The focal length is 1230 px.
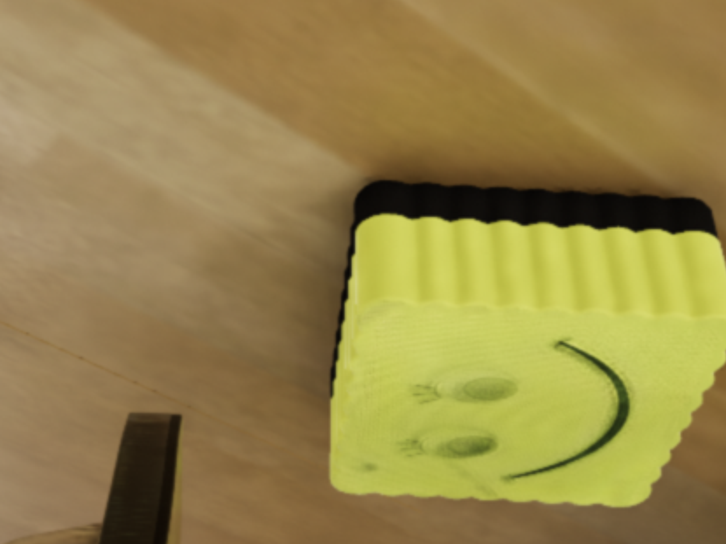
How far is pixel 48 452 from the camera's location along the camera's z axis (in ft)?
0.75

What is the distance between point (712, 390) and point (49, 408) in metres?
0.12

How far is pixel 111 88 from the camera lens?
0.517 feet

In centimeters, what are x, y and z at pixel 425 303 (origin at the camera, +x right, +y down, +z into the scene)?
(0.8, 0.4, 15.8)

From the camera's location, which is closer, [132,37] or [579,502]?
[132,37]

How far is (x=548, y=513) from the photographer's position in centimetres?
24.7

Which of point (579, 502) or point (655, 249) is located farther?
point (579, 502)

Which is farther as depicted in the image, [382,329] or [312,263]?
[312,263]

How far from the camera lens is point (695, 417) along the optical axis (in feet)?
0.72

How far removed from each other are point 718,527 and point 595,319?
0.11 m

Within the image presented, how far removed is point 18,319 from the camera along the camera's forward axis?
19.6 centimetres

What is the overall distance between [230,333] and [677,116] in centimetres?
7.8

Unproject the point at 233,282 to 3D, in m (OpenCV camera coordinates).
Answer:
(-0.020, 0.002, 0.189)

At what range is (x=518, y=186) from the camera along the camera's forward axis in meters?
0.17

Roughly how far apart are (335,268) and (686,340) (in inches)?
2.07

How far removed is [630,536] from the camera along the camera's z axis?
0.834 feet

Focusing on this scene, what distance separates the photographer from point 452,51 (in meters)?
0.15

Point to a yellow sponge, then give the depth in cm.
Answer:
(555, 362), 16.8 cm
